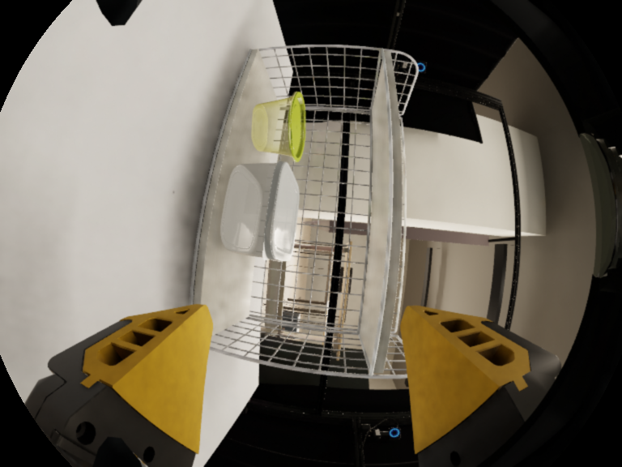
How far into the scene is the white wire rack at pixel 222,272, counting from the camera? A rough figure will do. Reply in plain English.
The picture puts the white wire rack at pixel 222,272 at a depth of 25 cm.
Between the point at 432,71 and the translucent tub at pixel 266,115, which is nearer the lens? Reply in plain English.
Of the translucent tub at pixel 266,115 and the point at 432,71, nearest the camera position is the translucent tub at pixel 266,115.
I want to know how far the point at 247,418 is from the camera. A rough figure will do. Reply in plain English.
The point at 247,418 lies at roughly 100 cm from the camera.
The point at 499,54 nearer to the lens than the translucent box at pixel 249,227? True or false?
False
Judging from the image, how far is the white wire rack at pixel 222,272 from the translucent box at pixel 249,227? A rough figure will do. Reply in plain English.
distance from the white wire rack at pixel 222,272 to the translucent box at pixel 249,227 is roughly 7 cm
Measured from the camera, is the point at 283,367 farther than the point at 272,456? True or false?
False
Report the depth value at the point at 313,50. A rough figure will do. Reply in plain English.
The range from the camera to the point at 313,50 is 103 cm.
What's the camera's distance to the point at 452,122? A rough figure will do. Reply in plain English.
The point at 452,122 lies at roughly 114 cm from the camera.
